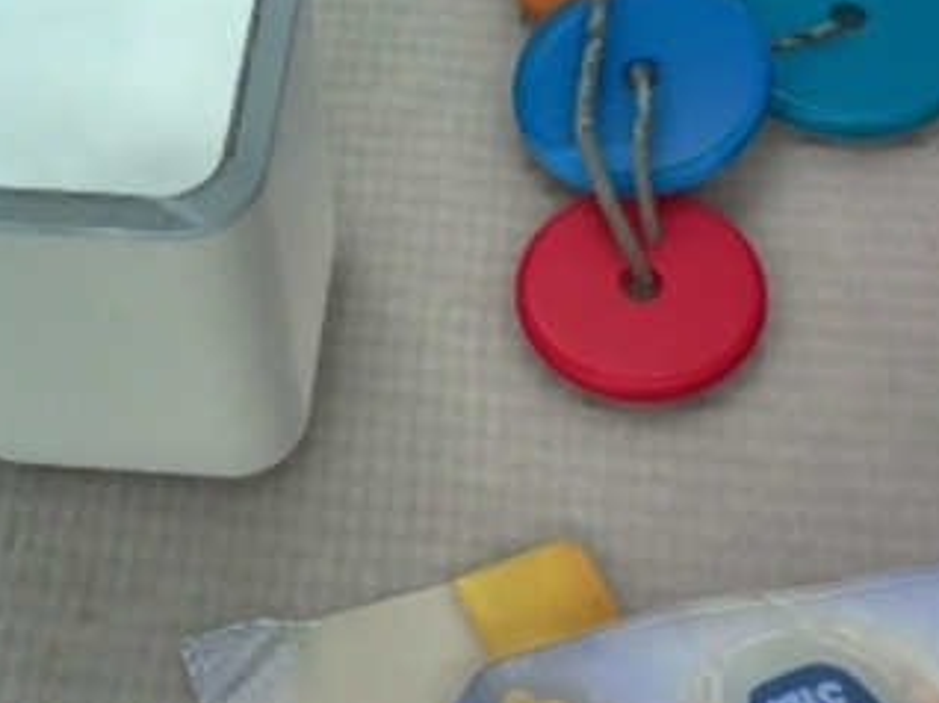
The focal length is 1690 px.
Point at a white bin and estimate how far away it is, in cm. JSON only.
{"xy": [93, 87], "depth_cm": 50.7}
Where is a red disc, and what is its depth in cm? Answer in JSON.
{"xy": [695, 252], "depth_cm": 65.3}
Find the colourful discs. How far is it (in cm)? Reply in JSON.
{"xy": [848, 7], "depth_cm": 72.2}
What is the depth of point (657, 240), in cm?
65.3
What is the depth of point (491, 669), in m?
0.491
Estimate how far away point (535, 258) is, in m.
0.654
